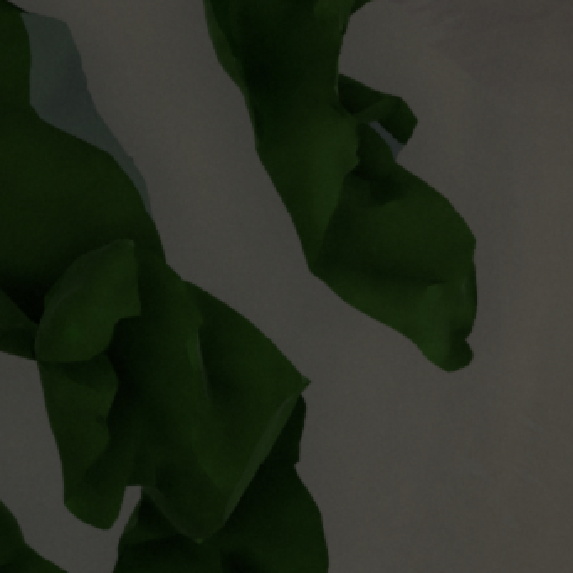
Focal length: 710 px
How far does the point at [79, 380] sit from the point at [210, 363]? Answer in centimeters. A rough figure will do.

About 2 centimeters.

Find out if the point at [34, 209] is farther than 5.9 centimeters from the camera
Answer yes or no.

Yes.

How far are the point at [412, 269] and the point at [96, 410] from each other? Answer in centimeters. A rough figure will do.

About 5 centimeters.

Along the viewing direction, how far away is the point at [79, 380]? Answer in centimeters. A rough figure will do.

About 9 centimeters.

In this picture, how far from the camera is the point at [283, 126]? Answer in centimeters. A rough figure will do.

About 10 centimeters.

